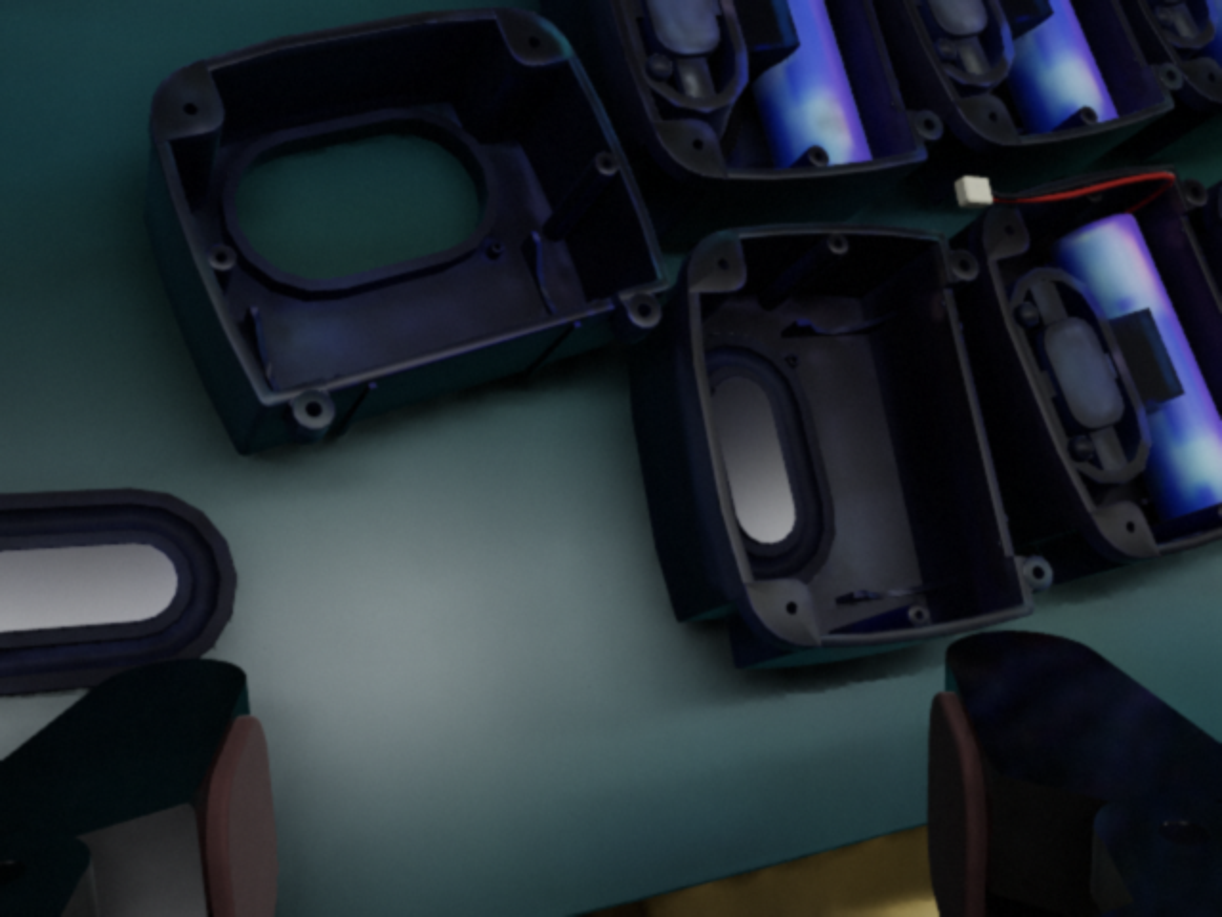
Question: To pick up the dark blue housing near (279,352), how wide is it across?
Answer: 8 cm

Question: How far away does the dark blue housing near (279,352) sit from the point where this was shot?
Answer: 25 cm

